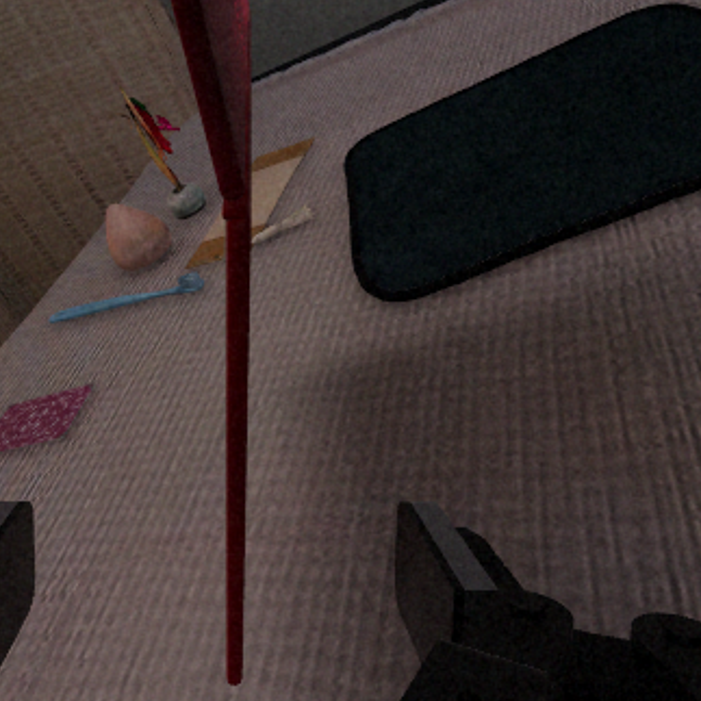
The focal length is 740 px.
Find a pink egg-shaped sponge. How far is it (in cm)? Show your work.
Position in the image: (131, 244)
Edge pixels: (106, 237), (171, 237)
Apparent span = 171 − 106 = 65 px
Real span ≈ 6.2 cm
Depth = focal length × real span / apparent span = 740 × 6.2 / 65 = 70.6 cm
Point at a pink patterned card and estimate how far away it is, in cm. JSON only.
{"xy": [40, 413], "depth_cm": 57.7}
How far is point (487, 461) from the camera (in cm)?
33.0
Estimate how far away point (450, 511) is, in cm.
31.8
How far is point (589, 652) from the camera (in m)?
0.10
